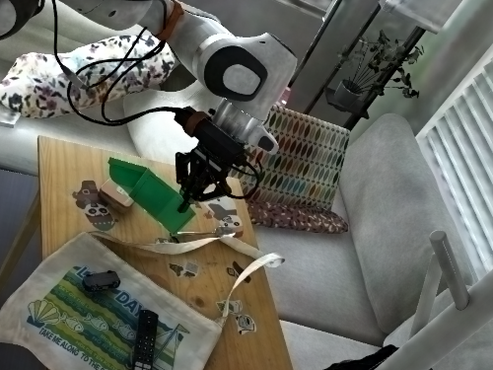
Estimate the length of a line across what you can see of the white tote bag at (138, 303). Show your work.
Physical size ≈ 34.4 cm
Edge pixels: (60, 247), (209, 354)
Apparent size = √((209 - 60)² + (354 - 247)²) = 183 px
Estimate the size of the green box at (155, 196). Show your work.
Physical size ≈ 19.5 cm
Edge pixels: (109, 158), (187, 223)
Apparent size = √((187 - 109)² + (223 - 158)²) = 102 px
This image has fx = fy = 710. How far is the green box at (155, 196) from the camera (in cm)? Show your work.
Depth = focal length · physical size / apparent size = 710 · 19.5 / 102 = 135.7 cm
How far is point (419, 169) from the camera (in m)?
2.63
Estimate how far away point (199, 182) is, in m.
1.29
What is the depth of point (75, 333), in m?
1.23
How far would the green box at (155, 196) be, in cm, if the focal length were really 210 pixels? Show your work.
Depth = focal length · physical size / apparent size = 210 · 19.5 / 102 = 40.1 cm
